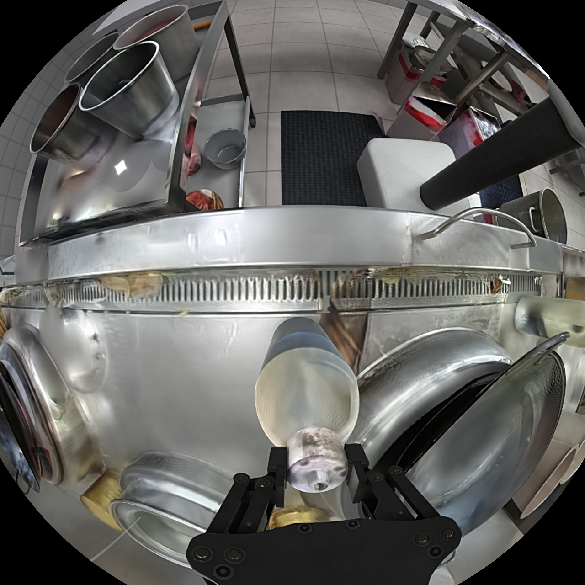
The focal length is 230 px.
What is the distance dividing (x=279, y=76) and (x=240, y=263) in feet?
4.868

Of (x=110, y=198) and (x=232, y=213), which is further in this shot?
(x=110, y=198)

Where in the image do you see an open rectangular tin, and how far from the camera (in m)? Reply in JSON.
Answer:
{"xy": [413, 120], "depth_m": 0.799}

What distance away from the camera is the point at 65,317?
0.367 m

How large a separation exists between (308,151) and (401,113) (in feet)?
1.732

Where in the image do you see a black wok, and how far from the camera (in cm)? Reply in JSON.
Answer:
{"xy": [488, 448], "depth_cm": 27.9}

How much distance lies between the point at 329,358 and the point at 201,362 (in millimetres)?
285

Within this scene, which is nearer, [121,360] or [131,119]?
[131,119]

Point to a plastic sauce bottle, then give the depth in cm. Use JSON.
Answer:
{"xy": [300, 361], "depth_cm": 15.8}

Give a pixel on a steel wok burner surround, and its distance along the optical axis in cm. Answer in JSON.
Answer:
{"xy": [422, 354], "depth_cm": 32.5}

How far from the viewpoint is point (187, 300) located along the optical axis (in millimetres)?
365

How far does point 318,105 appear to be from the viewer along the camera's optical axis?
101.1cm

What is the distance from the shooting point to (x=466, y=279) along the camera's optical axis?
361mm

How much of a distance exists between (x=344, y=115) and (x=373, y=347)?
1266 millimetres

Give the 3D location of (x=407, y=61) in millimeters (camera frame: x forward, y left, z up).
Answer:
(670, -613, 1229)

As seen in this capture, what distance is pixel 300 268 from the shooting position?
361 millimetres

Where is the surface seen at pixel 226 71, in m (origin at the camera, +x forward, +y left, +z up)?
(0.990, 0.434, 1.464)

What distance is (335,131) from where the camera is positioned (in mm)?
1016

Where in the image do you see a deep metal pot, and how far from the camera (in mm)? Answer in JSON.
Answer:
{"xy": [131, 87], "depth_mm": 196}

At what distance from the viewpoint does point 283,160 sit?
102.8 centimetres

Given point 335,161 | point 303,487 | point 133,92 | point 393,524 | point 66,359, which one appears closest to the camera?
point 393,524

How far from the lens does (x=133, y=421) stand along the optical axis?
0.380 metres
